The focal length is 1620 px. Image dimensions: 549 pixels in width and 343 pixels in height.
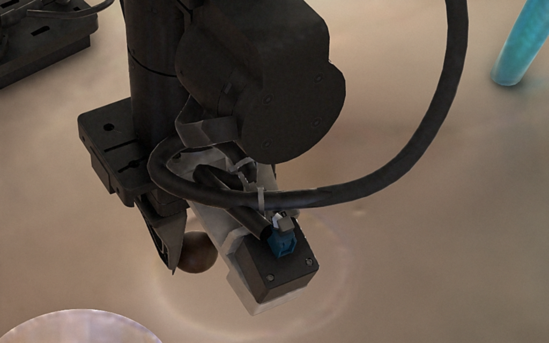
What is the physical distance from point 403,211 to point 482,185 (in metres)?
0.061

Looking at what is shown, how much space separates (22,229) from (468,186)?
11.81 inches

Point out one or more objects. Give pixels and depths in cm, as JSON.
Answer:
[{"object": "blue chair", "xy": [514, 61], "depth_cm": 115.5}]

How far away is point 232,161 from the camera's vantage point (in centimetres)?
79.4

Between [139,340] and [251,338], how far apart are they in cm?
10.0

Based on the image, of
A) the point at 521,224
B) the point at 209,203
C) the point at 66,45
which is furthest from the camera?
the point at 66,45

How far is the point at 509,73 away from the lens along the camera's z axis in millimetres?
1164

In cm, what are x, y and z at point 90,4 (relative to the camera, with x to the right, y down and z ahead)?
(-14.0, -12.7, 122.8)

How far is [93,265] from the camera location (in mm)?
1037

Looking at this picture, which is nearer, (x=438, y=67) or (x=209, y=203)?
(x=209, y=203)

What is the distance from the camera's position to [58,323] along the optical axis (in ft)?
3.030

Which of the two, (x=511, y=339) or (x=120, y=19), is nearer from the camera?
(x=511, y=339)

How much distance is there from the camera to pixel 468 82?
117.4cm

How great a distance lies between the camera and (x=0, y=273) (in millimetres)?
1030

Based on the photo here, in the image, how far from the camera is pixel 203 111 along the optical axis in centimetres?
77.3

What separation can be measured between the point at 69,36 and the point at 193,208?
39.2 cm

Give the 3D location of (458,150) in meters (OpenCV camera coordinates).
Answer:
(0.128, -0.014, 1.122)

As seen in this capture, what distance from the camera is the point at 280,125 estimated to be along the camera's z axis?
2.383ft
